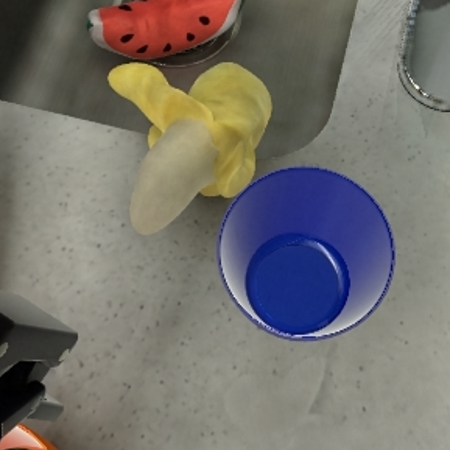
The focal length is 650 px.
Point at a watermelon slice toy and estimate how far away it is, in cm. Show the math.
Location: (159, 35)
Endpoints: (95, 41), (242, 6)
Size in pixels = √((242 − 95)² + (41 − 6)²) = 151 px
Physical size ≈ 12.5 cm
Distance from the camera = focal length × physical size ÷ size in pixels = 650 × 12.5 ÷ 151 = 53.8 cm
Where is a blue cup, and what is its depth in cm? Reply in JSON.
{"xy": [302, 235], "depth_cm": 34.9}
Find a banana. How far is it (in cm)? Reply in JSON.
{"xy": [232, 100], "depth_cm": 34.4}
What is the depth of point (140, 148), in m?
0.38
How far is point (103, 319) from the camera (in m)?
0.34
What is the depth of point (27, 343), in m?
0.19
